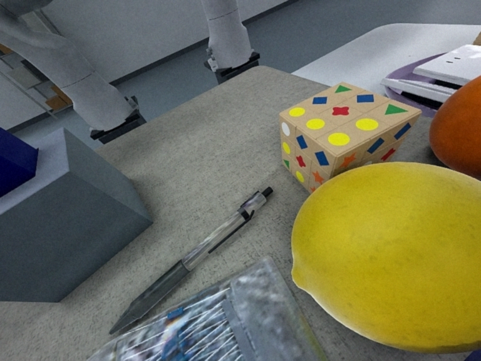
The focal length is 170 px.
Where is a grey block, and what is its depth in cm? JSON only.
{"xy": [42, 237], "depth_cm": 10.4}
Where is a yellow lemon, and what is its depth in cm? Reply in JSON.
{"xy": [409, 279], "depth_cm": 4.4}
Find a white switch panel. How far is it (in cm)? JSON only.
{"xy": [419, 91], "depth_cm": 18.5}
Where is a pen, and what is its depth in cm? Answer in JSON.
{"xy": [243, 213], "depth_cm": 12.8}
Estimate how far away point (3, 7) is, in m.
0.357
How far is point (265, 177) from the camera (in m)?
0.156
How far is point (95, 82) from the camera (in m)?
0.494
